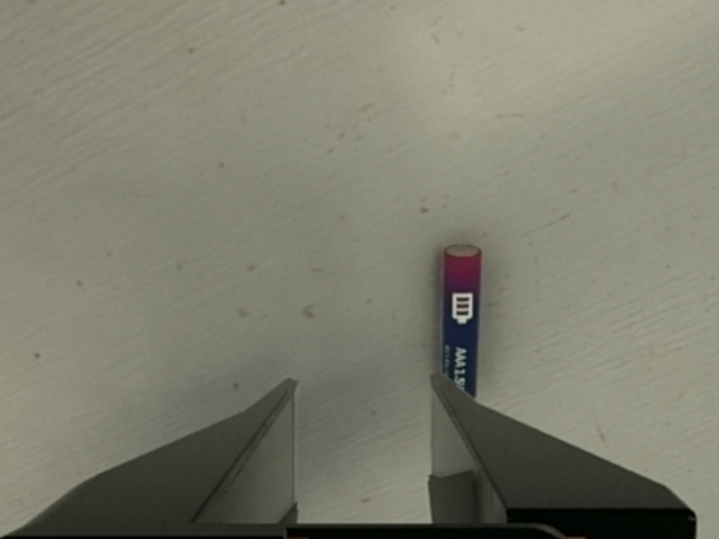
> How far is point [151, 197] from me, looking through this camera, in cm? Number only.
20.7
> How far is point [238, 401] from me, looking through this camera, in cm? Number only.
23.0
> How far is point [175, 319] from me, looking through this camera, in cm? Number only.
22.0
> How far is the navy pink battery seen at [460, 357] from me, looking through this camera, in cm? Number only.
21.0
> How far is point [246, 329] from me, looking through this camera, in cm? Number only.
22.1
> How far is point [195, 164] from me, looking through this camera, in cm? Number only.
20.3
